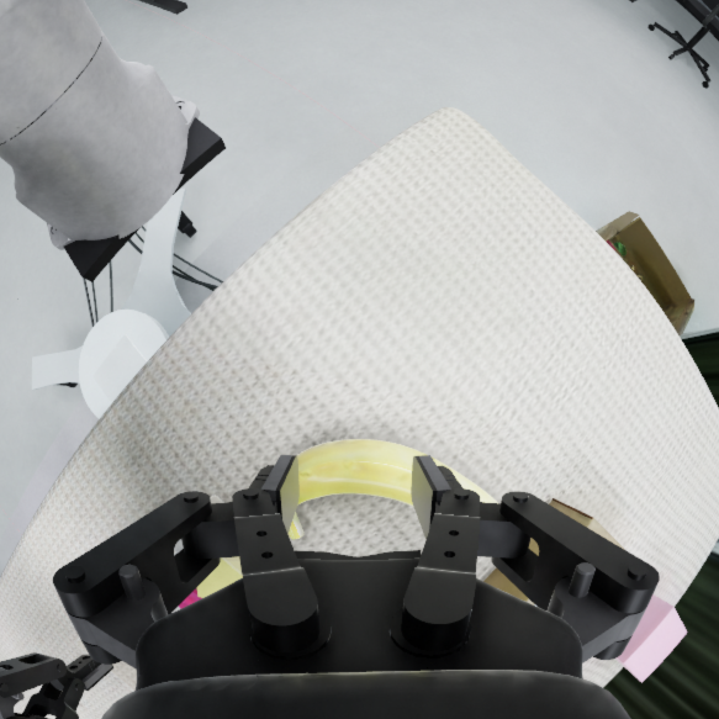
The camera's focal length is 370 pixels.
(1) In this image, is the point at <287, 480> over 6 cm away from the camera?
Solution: yes
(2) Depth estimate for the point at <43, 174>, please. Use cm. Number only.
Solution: 15.9
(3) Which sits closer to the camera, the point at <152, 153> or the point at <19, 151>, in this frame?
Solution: point at <19, 151>
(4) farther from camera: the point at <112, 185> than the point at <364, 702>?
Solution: yes
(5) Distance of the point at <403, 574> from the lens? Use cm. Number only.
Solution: 7.2
